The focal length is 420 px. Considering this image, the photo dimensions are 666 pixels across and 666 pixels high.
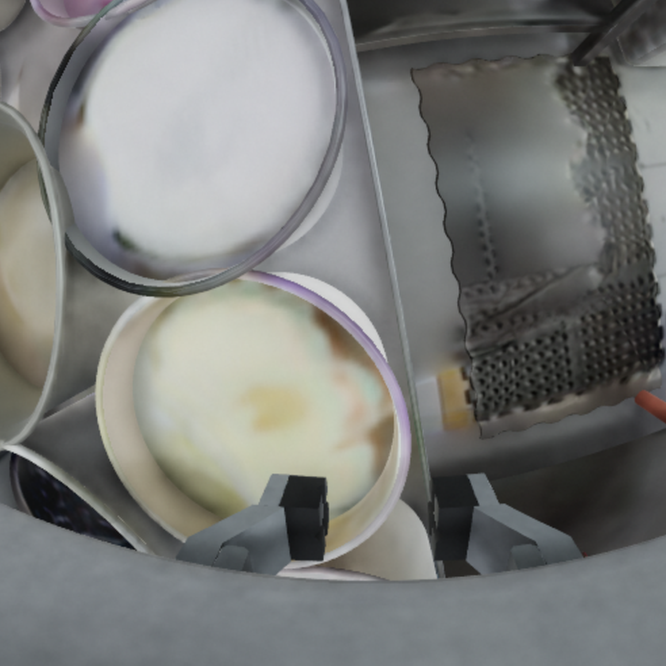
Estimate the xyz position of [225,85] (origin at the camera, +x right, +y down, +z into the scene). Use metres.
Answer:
(-0.039, -0.083, 0.123)

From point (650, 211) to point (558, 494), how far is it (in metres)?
0.79

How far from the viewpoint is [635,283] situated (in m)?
0.88

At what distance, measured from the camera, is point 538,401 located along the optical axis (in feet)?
3.22

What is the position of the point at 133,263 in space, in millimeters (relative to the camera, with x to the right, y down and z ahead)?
(-74, -23, 140)

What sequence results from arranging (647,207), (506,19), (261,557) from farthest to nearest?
(647,207) > (506,19) > (261,557)

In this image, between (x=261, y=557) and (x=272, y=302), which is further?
(x=272, y=302)

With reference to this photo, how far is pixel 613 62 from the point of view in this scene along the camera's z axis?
760 millimetres

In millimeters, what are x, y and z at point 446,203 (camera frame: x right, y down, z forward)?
(261, -298, 908)

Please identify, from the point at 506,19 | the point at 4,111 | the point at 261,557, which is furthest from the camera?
the point at 506,19

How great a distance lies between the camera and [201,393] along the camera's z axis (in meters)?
0.17

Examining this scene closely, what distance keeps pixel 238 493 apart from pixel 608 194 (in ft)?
3.52

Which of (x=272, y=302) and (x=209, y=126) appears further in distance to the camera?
(x=272, y=302)

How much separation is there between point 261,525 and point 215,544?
1.3 cm

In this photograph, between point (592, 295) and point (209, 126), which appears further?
point (592, 295)

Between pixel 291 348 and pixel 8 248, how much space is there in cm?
19.4

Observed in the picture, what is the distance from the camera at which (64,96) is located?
12.6cm

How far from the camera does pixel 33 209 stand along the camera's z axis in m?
0.19

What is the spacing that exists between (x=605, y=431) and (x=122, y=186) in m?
1.24

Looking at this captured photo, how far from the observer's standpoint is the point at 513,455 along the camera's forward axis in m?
1.03

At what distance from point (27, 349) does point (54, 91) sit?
15.4 cm

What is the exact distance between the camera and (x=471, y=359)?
981 mm

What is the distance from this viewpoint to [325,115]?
0.399 feet
